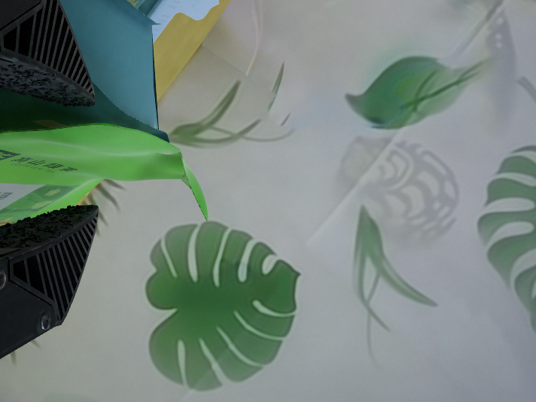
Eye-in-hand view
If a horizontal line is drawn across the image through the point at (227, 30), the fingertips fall below it.
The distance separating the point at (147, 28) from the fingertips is 113 millimeters.
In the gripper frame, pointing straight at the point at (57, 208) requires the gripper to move down.
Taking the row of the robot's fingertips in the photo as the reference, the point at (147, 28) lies above it.
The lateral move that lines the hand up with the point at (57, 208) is 75 millimeters to the left.
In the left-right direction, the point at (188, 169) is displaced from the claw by 22 millimeters to the right.
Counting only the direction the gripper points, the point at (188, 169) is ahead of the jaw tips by 66 millimeters.
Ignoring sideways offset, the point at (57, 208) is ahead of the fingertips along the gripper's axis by 119 millimeters.
